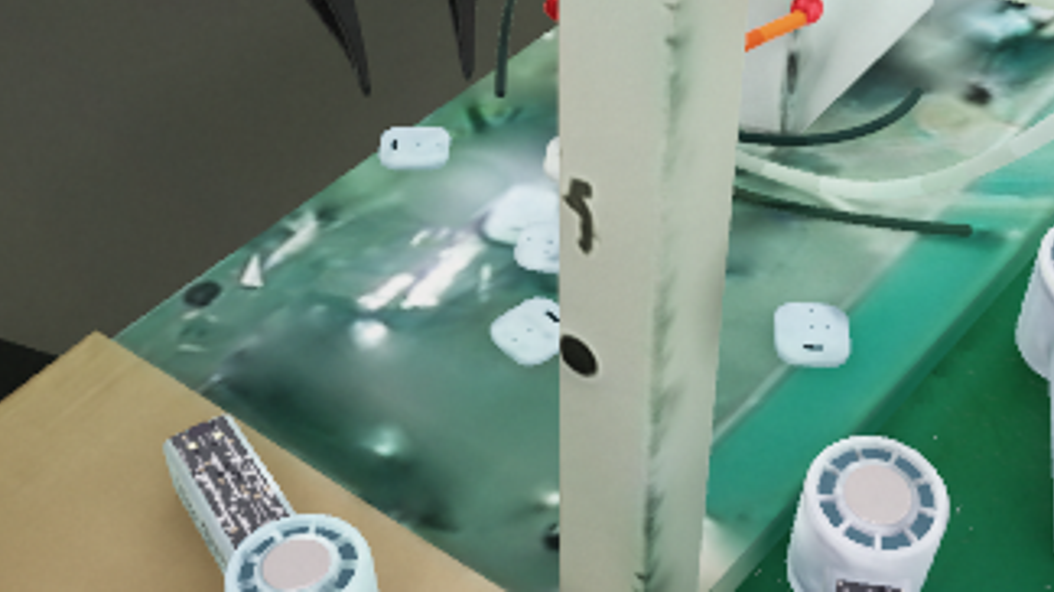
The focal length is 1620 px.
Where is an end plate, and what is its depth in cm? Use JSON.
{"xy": [395, 154], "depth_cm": 84.6}
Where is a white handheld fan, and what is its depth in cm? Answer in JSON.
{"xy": [860, 528], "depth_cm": 59.3}
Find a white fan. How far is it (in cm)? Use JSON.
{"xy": [235, 528], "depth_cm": 61.4}
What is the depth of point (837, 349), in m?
0.720
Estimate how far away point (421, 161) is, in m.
0.841
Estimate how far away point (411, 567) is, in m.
0.645
